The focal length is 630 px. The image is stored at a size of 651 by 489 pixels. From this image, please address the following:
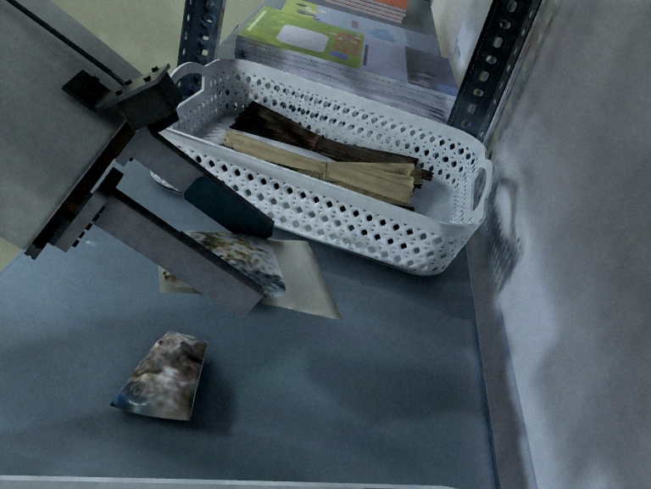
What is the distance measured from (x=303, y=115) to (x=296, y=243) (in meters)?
0.429

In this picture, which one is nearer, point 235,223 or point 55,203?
point 55,203

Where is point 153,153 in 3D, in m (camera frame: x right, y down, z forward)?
(-0.099, -0.053, 0.361)

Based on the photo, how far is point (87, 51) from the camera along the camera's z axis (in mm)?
340

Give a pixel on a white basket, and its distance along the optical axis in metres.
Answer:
(323, 226), 0.577 metres

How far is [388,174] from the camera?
69.8 centimetres

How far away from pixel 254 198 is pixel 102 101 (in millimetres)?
276

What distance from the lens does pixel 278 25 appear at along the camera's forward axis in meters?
0.915

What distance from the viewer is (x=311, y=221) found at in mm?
577

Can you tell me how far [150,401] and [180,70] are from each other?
401 millimetres

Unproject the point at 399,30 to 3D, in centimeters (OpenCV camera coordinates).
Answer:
(14.8, -42.5, 124.8)

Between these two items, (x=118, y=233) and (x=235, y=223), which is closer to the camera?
(x=118, y=233)

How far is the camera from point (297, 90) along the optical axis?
30.65 inches

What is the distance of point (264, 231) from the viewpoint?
15.15 inches

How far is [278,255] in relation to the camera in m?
0.371

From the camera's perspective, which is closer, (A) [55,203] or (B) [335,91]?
(A) [55,203]

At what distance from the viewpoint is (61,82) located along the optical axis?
30.0cm

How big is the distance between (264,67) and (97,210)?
0.543m
